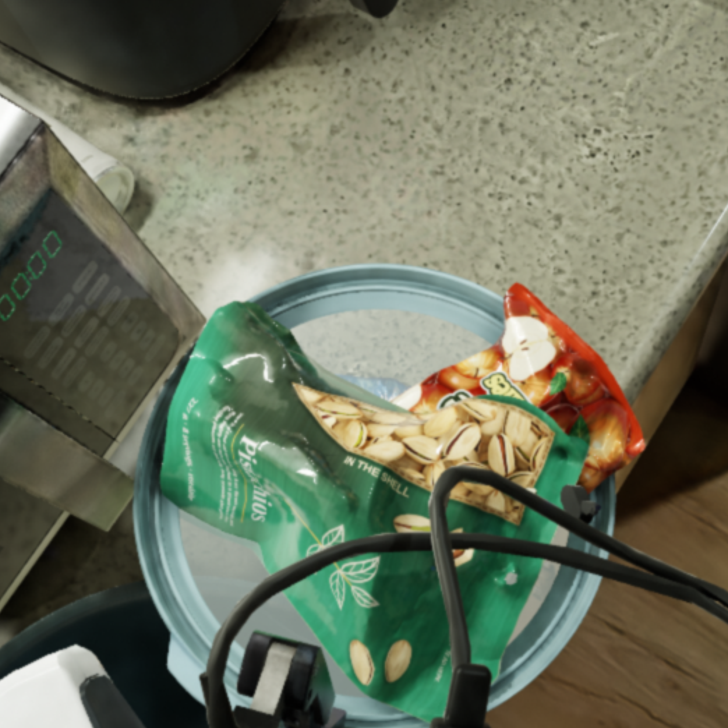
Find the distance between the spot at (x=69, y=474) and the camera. 63.4 centimeters.
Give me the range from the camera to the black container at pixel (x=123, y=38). 78.1 centimeters.
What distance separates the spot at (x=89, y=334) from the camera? 66.0 centimeters.
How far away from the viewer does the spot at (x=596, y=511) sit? 46.1 centimeters.
